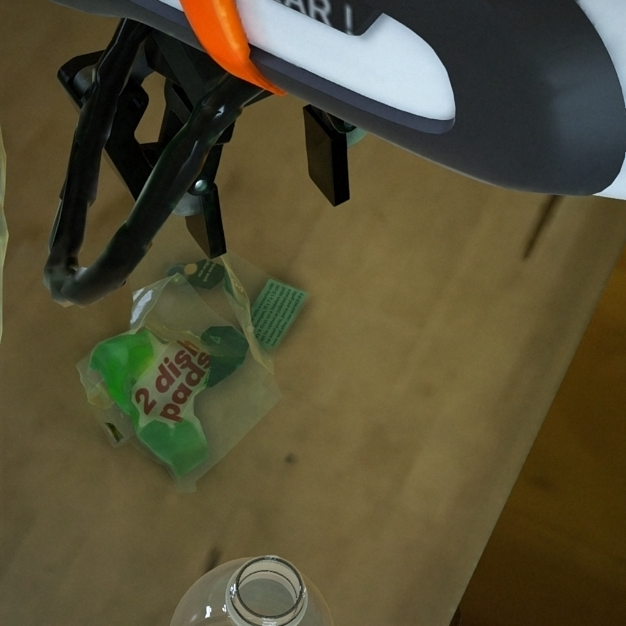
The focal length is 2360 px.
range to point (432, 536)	106cm.
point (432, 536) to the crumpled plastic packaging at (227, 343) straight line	13cm.
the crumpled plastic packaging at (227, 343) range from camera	108cm.
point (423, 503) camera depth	107cm.
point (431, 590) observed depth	105cm.
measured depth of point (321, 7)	52cm.
